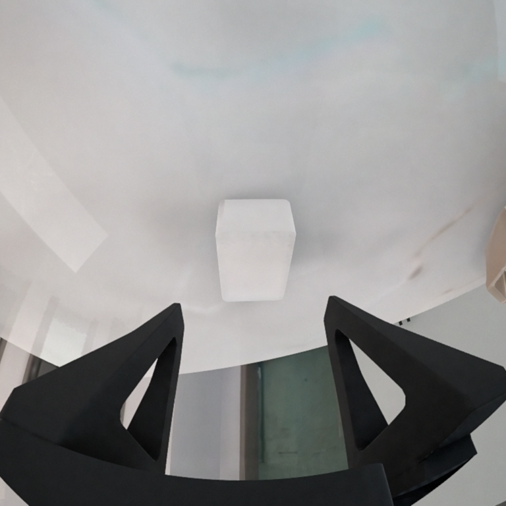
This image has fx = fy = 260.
The small white charger cube: lateral and vertical shift needed to align the TCP in m? Answer in a sentence. -> In the plane normal to the approach direction, the tool must move to align with the small white charger cube by 0.006 m to the right and 0.030 m up.
Lateral shift needed to align the end effector with the spot at (262, 269) in m? Answer in a sentence. -> In the left-right direction, the spot at (262, 269) is displaced from the claw by 0.004 m to the right.
What's the tool-frame vertical offset between the gripper's line and the spot at (262, 269) in m? Answer in a sentence. -> In the gripper frame, the vertical correction needed to align with the spot at (262, 269) is 0.011 m up.
